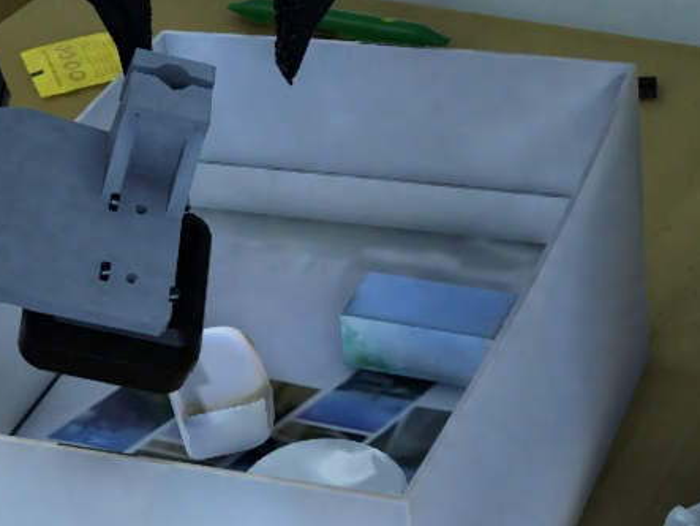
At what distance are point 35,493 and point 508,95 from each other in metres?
0.297

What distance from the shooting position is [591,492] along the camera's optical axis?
0.858 m

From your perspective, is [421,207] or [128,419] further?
[421,207]

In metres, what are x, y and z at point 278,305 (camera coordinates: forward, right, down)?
(0.897, -0.031, 0.018)

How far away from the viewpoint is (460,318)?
2.747ft

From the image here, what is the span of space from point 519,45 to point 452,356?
40.3cm

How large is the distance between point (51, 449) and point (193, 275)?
0.202 meters

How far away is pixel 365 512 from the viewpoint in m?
0.639

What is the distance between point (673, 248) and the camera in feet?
3.295

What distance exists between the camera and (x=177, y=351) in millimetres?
480

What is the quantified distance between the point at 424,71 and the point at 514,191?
0.066 meters

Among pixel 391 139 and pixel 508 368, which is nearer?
pixel 508 368

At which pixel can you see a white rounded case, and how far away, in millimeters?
[209,398], 804 millimeters

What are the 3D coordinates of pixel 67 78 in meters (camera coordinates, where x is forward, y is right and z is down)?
(1.216, -0.166, -0.109)

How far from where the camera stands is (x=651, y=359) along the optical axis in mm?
931

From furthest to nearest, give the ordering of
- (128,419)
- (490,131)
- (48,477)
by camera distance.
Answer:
1. (490,131)
2. (128,419)
3. (48,477)

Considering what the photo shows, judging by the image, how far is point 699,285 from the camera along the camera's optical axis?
0.976 meters

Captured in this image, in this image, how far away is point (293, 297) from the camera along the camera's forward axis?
2.956ft
